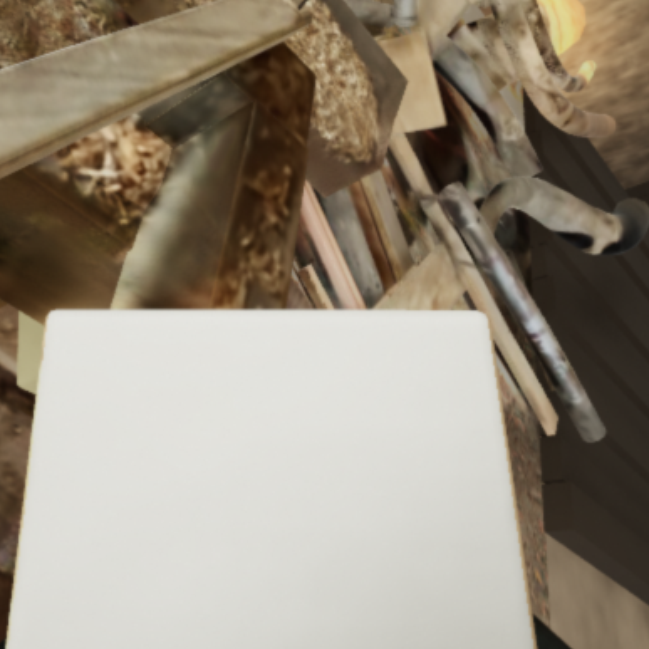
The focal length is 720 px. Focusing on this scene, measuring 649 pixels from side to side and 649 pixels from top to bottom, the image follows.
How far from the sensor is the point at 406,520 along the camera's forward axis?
73mm

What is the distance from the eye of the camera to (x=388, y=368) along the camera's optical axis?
78 millimetres

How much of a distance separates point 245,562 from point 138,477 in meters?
0.014

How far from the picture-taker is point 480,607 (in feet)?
0.233

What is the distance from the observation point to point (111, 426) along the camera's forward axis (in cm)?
7.5

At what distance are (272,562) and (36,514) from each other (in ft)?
0.080

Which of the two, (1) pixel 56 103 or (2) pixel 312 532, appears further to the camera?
(1) pixel 56 103

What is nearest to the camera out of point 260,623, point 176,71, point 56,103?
point 260,623

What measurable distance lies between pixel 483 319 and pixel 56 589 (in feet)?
0.169

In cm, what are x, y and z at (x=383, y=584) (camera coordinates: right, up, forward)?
(0.5, -2.4, 7.1)

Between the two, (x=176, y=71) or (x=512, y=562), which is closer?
(x=512, y=562)

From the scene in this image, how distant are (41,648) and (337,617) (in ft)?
0.092

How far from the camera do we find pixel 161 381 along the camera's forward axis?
3.03 inches

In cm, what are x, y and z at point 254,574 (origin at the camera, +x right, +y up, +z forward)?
(-0.7, -2.4, 7.1)

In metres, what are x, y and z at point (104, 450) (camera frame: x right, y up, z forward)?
(-0.023, -0.013, 0.074)

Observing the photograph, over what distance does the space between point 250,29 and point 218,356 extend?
0.944 feet

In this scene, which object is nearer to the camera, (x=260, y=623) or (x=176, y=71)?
(x=260, y=623)

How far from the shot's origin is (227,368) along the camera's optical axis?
7.8cm

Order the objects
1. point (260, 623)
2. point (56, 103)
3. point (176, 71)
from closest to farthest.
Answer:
1. point (260, 623)
2. point (56, 103)
3. point (176, 71)

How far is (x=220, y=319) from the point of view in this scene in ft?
0.260

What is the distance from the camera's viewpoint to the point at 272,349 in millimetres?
78

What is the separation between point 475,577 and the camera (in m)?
0.072
